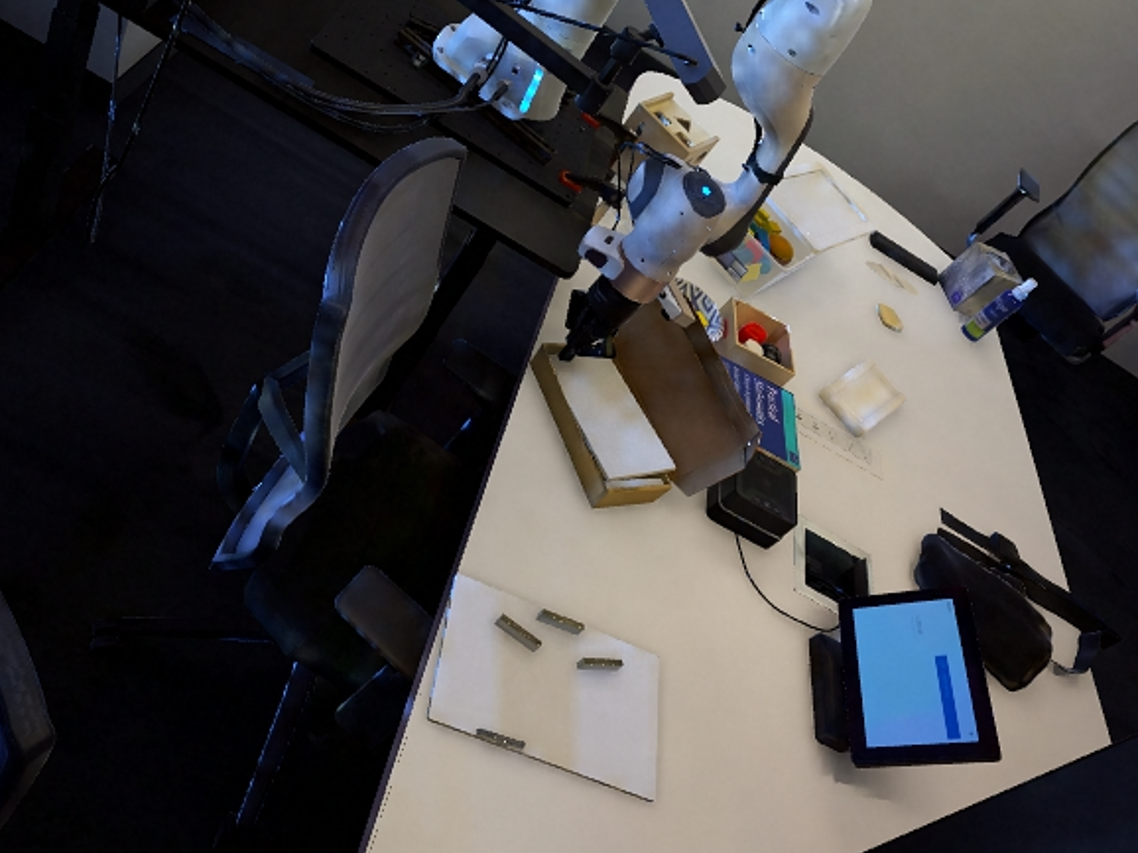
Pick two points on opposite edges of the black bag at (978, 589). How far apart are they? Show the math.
Actual size ≈ 37.4 cm
Opposite edges: (921, 542), (1078, 673)
Size in the image = √((1078 - 921)² + (673 - 542)²) = 204 px
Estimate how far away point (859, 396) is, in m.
1.93
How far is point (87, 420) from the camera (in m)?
1.97
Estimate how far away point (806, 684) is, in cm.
142.4
